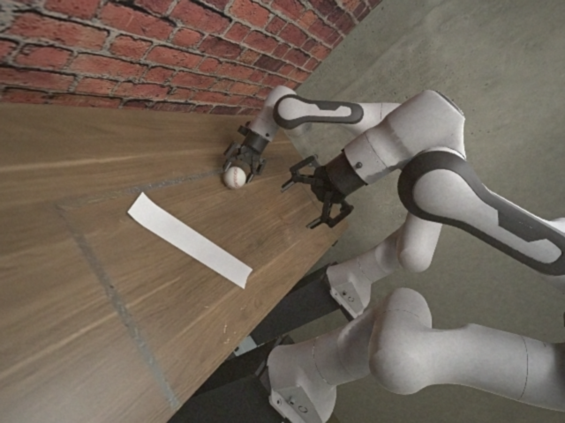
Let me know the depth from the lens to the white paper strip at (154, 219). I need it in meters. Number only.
0.768

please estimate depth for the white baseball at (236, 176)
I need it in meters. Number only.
1.020

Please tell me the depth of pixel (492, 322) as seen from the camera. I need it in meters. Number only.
1.475

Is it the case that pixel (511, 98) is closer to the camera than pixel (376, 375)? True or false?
false

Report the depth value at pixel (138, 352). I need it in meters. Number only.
0.583

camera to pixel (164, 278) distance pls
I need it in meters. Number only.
0.706

